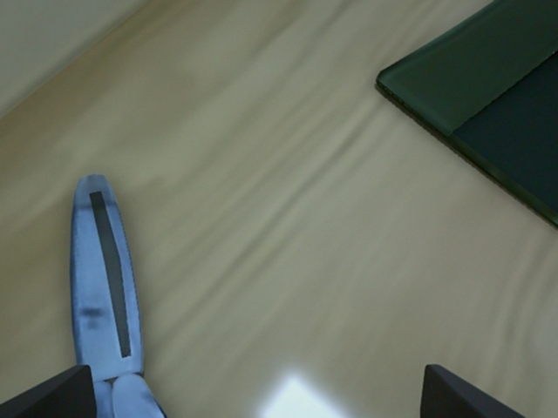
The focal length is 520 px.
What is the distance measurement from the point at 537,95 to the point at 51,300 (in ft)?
0.668

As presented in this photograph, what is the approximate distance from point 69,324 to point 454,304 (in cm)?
12.8

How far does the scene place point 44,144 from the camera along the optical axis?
20.6 centimetres

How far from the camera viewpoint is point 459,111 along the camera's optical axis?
20.9 centimetres

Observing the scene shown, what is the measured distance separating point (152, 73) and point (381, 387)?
0.156 metres

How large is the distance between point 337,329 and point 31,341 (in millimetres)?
99

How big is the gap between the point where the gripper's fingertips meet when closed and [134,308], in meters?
0.068

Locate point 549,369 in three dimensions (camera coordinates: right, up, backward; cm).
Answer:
(8.6, -5.1, -16.5)

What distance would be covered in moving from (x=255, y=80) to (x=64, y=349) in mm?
129

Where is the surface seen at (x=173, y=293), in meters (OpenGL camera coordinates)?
(-0.036, -0.028, -0.177)

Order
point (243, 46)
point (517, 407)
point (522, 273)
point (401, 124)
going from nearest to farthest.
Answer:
point (517, 407)
point (522, 273)
point (401, 124)
point (243, 46)

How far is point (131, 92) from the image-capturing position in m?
0.220

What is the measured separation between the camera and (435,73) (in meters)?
0.219

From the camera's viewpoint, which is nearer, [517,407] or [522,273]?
[517,407]

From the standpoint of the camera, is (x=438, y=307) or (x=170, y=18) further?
(x=170, y=18)

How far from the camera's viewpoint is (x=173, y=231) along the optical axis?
18.8 centimetres

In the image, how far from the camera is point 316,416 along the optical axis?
158 mm

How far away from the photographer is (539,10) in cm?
23.9

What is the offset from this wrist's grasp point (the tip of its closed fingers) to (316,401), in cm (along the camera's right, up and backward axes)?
(1.6, -2.0, -4.7)

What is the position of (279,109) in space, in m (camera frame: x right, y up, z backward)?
(0.000, 0.041, -0.216)

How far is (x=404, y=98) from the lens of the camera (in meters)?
0.212

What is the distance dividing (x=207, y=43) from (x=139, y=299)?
121 mm

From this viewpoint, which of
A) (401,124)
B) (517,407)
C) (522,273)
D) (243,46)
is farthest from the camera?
(243,46)

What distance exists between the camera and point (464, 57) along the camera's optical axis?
0.734ft

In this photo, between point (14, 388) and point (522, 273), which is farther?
point (522, 273)

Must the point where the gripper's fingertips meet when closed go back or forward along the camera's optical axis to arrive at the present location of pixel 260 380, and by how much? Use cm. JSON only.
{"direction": "forward", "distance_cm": 5.0}

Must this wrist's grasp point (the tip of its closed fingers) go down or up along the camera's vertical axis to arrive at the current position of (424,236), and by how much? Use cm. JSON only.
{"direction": "up", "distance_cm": 2.9}
